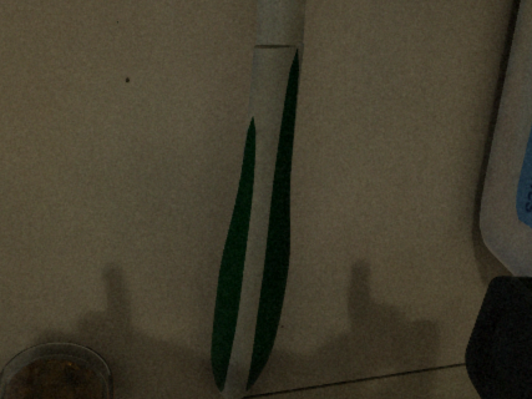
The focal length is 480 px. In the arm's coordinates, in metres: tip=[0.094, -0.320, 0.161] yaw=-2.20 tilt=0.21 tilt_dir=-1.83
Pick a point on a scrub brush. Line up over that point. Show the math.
Scrub brush: at (277, 69)
Going straight down, the gripper lands at: (170, 142)
Error right in the picture ~ 0.020 m
Error up in the picture ~ 0.034 m
Picture right, in the arm's axes = (cos(yaw), sin(yaw)) = (cos(-2.20), sin(-2.20)) = (-0.589, -0.808)
Picture up, in the arm's axes = (-sin(yaw), cos(yaw)) = (0.808, -0.589)
Move = error right * picture right + error up * picture up = 0.020 * (-0.589, -0.808) + 0.034 * (0.808, -0.589) = (0.016, -0.036) m
Goal = tip + move = (0.094, -0.320) + (0.016, -0.036) = (0.110, -0.356) m
Length of the move = sqrt(0.016**2 + (-0.036)**2) = 0.039 m
Lined up to begin with (within 0.02 m)? 0.039 >= 0.02, so no
